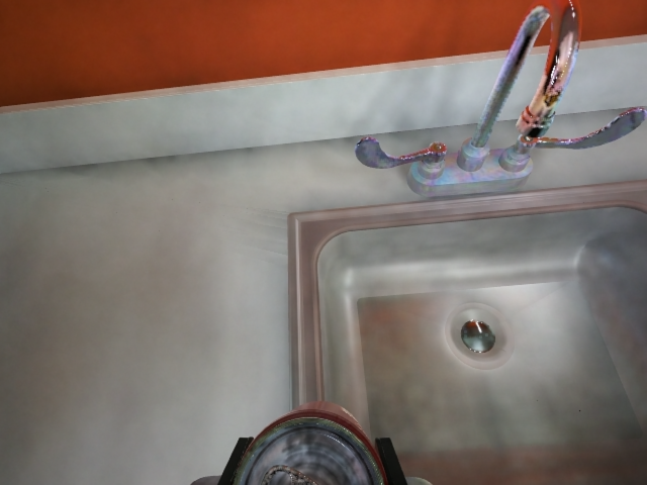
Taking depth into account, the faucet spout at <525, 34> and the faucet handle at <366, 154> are 6.7 inches apart.
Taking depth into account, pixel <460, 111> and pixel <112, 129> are 18.9 inches apart.
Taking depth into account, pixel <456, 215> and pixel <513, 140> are 6.1 inches apart.
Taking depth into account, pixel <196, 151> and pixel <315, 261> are 10.2 inches apart.
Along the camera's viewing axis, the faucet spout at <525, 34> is 11.7 inches out.
